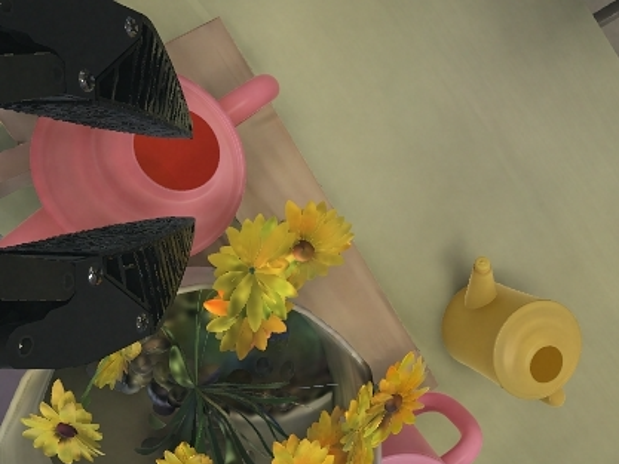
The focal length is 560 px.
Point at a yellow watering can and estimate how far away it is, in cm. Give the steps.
Pixel: (511, 356)
Edges: (452, 297), (572, 371)
Apparent size = √((572 - 452)² + (371 - 297)²) = 141 px
Real size ≈ 14.2 cm
Distance = focal length × real size / apparent size = 560 × 14.2 / 141 = 56.4 cm
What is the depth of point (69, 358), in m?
0.118
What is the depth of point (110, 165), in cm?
26.7
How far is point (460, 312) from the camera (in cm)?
58.4
